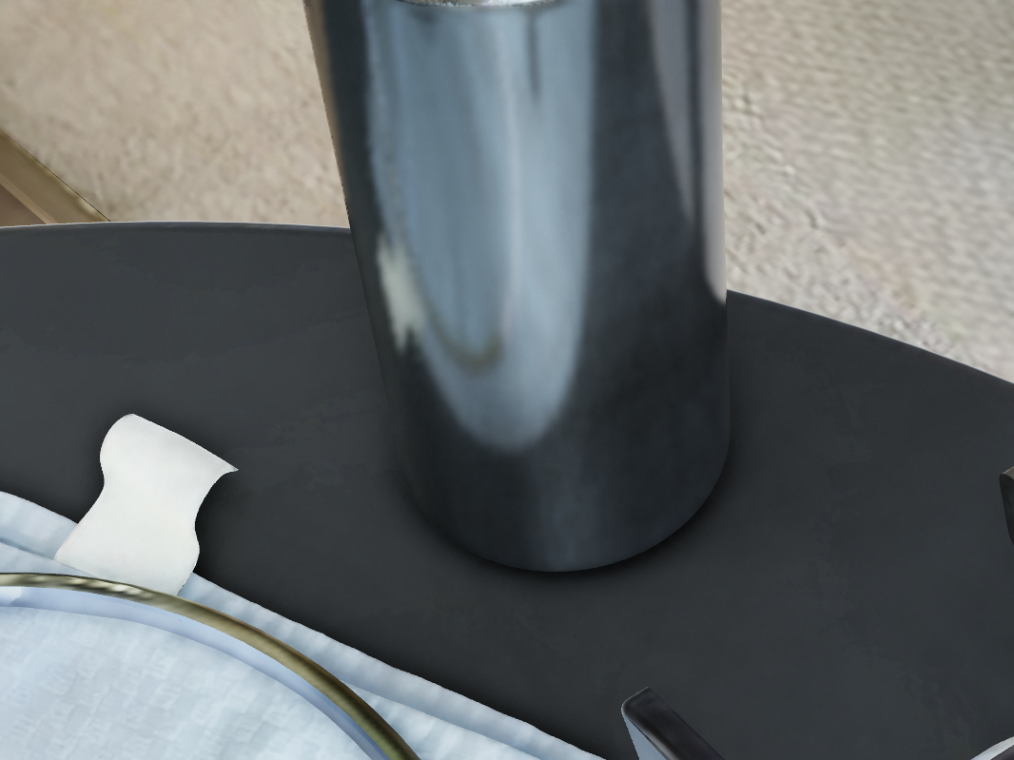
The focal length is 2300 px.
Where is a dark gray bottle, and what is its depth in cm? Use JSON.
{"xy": [596, 286], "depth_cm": 48.5}
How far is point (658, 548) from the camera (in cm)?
57.3
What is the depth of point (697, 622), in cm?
55.9
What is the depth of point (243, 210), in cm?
166.7
